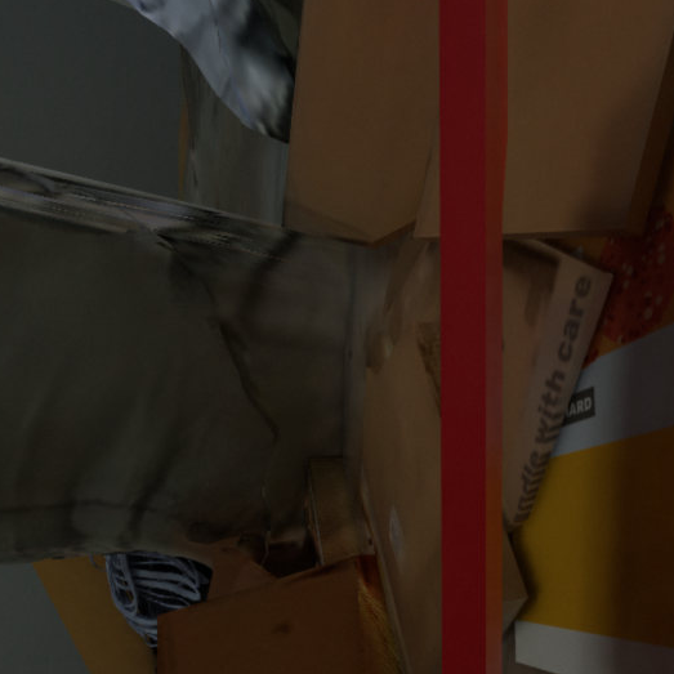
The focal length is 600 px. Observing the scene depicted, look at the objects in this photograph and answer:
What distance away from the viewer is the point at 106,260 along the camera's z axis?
784 mm

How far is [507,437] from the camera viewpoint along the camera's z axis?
408 mm

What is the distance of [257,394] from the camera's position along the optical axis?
784 millimetres

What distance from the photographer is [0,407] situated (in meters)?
0.729

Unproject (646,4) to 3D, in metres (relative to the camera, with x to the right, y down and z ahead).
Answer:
(0.155, -0.157, 0.315)

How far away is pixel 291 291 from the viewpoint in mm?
821

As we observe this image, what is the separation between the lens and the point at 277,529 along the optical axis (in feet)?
2.555

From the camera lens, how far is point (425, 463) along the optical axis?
48.3 cm

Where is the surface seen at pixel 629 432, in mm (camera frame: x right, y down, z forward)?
(157, 50, 296)

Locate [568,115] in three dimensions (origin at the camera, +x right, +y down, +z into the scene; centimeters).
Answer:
(13.4, -11.9, 35.9)

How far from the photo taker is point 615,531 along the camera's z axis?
0.955 ft

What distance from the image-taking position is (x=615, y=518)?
0.293 meters
